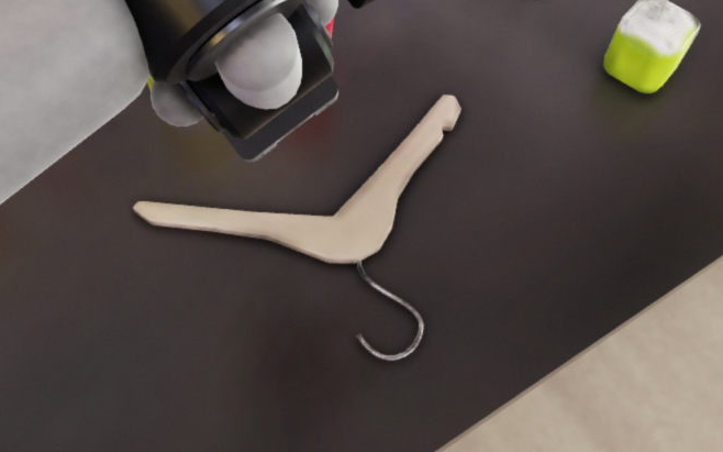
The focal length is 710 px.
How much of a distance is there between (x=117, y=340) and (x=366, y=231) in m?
0.217

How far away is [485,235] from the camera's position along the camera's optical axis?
61.1 cm

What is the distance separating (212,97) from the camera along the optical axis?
0.255 meters

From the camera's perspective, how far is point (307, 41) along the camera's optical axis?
25.9cm

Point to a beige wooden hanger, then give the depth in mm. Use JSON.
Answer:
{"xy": [351, 243], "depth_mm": 592}

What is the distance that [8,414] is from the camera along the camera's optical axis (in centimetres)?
51.4

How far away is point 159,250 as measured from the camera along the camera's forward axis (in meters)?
0.590

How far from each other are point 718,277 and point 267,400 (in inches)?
48.05

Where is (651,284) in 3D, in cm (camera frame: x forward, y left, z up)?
(59.4, -23.6, -4.7)

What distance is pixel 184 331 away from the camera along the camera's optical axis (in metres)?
0.553

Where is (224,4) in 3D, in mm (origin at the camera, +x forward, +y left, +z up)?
(195, 38, 62)

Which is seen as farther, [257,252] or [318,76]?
[257,252]

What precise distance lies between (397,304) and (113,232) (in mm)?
247

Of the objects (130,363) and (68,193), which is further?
(68,193)

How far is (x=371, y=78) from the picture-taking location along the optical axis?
2.296ft

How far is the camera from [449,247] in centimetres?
60.3

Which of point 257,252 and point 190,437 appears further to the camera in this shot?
point 257,252

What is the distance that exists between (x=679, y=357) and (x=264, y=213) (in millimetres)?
1055
